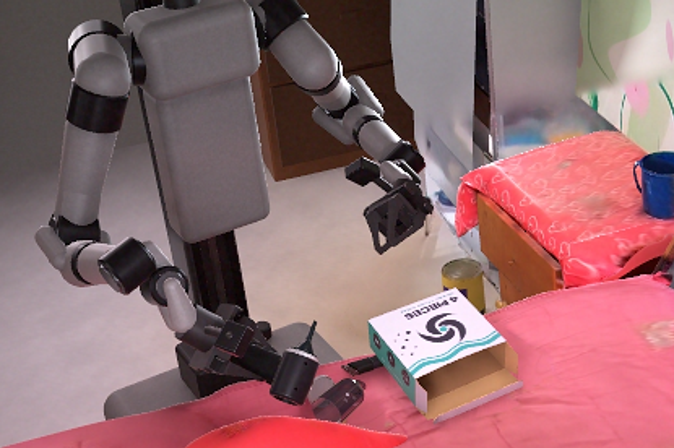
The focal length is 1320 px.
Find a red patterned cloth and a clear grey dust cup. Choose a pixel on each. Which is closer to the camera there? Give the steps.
Red patterned cloth: at (574, 202), depth: about 233.9 cm
Clear grey dust cup: at (351, 392), depth: about 197.8 cm
Compare the depths: 197.8 < 233.9
Answer: clear grey dust cup
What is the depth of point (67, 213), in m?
2.046
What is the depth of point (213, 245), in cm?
244.2
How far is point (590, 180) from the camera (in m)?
2.402
